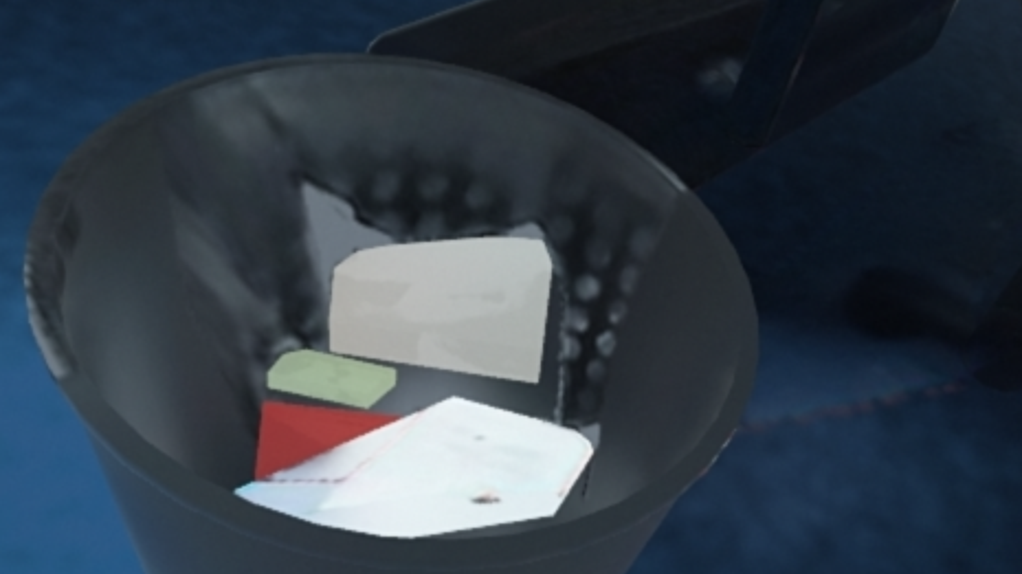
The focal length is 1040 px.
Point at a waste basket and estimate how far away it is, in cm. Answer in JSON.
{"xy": [346, 550], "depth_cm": 27.2}
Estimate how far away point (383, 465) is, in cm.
46.0
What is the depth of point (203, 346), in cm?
44.3
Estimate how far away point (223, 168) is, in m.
0.399
